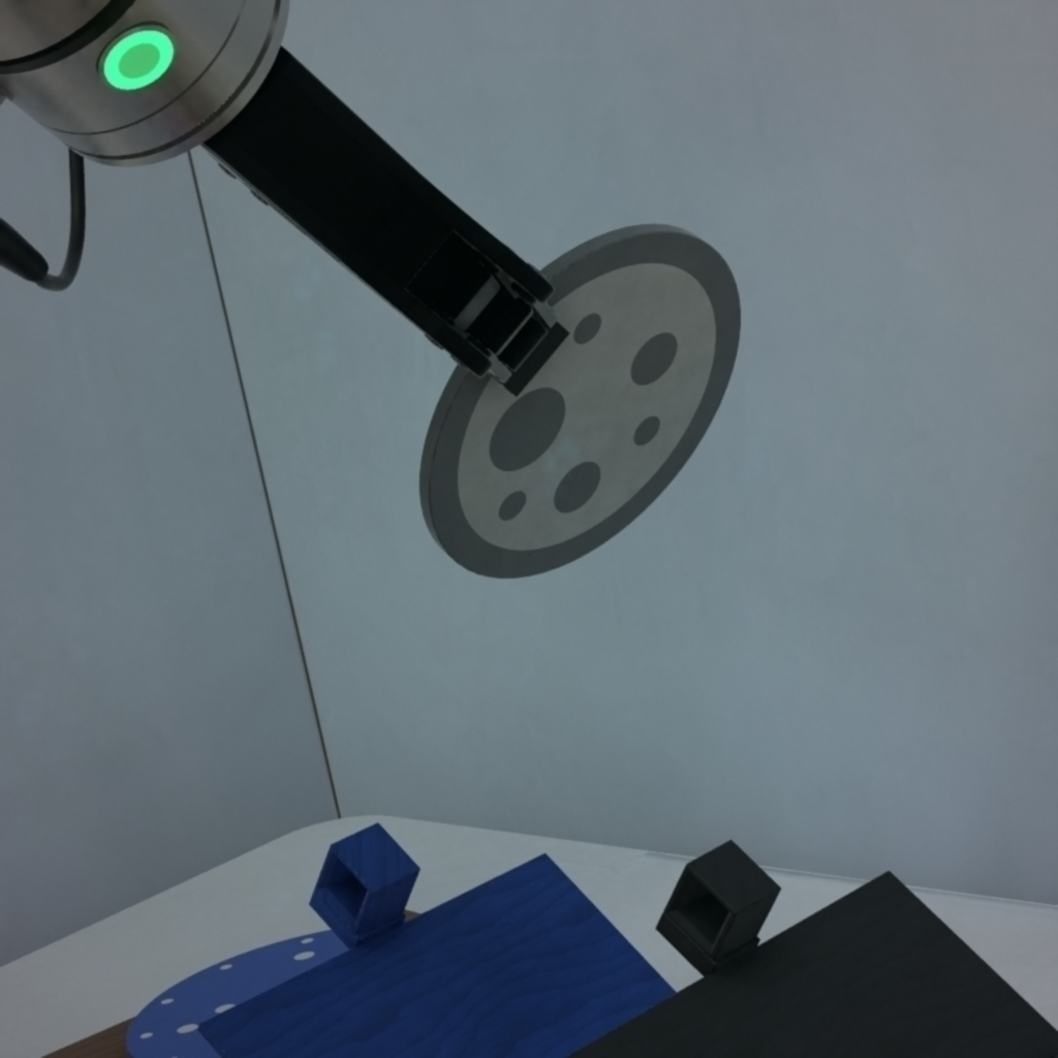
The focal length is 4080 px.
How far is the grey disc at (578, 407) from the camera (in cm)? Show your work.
Real span ≈ 9.2 cm
Edges: (448, 554), (717, 250)
Span in pixels = √((717 - 448)² + (554 - 250)²) = 406 px
Distance from the camera = focal length · real span / span in pixels = 4080 · 9.2 / 406 = 92.5 cm
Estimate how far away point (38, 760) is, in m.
1.360
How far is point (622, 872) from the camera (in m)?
1.309
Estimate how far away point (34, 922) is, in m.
1.362
